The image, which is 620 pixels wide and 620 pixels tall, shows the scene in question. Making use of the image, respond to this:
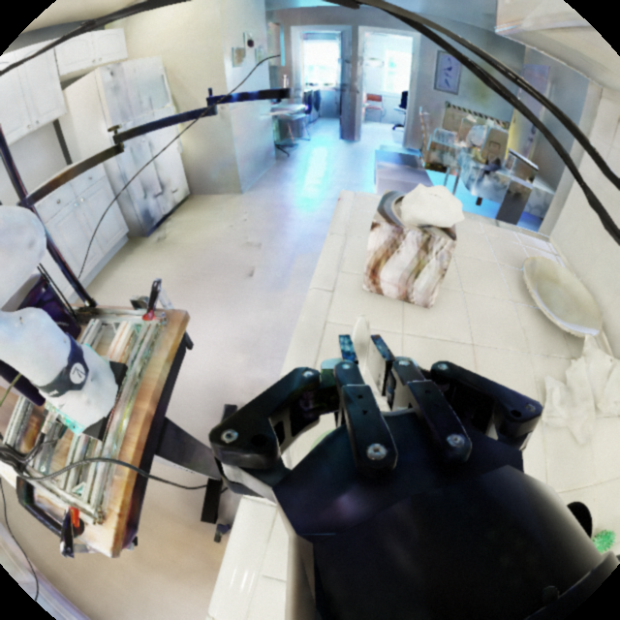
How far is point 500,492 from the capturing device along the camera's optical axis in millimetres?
34

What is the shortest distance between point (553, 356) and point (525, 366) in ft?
0.270

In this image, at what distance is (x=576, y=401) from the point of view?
0.859 ft

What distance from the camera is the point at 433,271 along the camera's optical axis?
13.84 inches

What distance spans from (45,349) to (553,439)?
2.457 feet

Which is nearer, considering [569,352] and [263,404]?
[263,404]

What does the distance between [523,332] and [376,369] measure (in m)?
0.390

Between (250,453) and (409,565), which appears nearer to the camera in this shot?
(409,565)

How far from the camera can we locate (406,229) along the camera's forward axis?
320mm

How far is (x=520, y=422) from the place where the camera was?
75 mm

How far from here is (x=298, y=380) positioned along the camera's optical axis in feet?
0.373

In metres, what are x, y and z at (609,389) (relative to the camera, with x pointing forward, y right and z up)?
(0.243, 0.491, -0.131)

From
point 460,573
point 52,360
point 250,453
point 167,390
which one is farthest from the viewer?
point 167,390

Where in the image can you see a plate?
(572, 315)

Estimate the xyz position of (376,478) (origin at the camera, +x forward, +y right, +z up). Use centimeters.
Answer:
(6.6, 1.9, -4.7)

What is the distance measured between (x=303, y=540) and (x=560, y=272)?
2.283ft

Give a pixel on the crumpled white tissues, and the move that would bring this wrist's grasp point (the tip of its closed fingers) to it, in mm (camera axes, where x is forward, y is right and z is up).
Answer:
(576, 400), offset (92, 375, -112)

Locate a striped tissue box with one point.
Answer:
(401, 254)

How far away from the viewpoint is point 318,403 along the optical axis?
0.121 m

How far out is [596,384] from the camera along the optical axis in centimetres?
26.7
